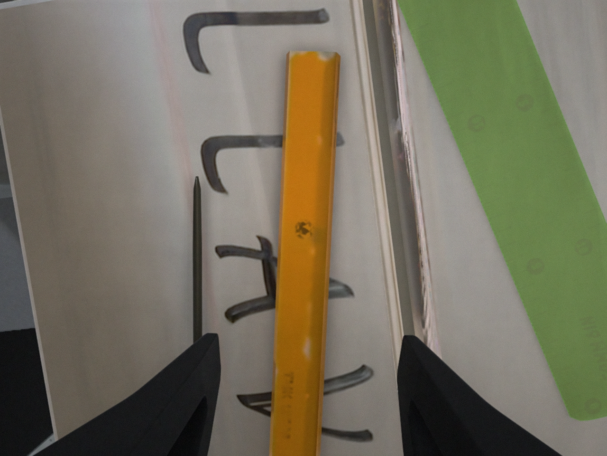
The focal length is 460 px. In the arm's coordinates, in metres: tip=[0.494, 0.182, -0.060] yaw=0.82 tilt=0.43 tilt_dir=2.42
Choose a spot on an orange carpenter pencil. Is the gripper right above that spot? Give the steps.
Orange carpenter pencil: at (300, 411)
Going straight down, the gripper lands at: (311, 320)
Offset right in the image ≈ -0.002 m
Offset up in the image ≈ -0.030 m
Image right, in the arm's axes = (cos(yaw), sin(yaw)) = (cos(0.82), sin(0.82)) = (0.682, 0.731)
Image up, in the arm's axes = (-sin(yaw), cos(yaw)) = (-0.731, 0.682)
Move = offset right × image right + offset up × image up = -0.002 × (0.682, 0.731) + (-0.030) × (-0.731, 0.682) = (0.021, -0.022) m
Target = tip + move = (0.494, 0.182) + (0.021, -0.022) = (0.515, 0.160) m
Distance to move = √(0.021² + (-0.022)²) = 0.030 m
Lined up (within 0.02 m)? 0.030 ≥ 0.02, so no
